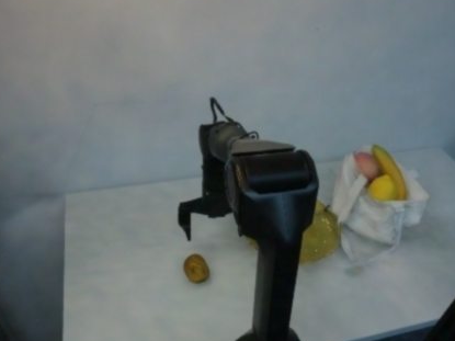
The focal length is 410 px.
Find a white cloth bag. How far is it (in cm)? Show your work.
Location: (380, 215)
Edge pixels: (334, 190), (411, 226)
Span in pixels = sqrt((411 - 334)^2 + (226 - 190)^2) = 85 px
Physical span ≈ 21.5 cm
Depth = focal length * physical span / span in pixels = 410 * 21.5 / 85 = 103.7 cm
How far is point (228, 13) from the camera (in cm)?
89.0
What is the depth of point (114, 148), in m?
1.034
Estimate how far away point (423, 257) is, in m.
1.013
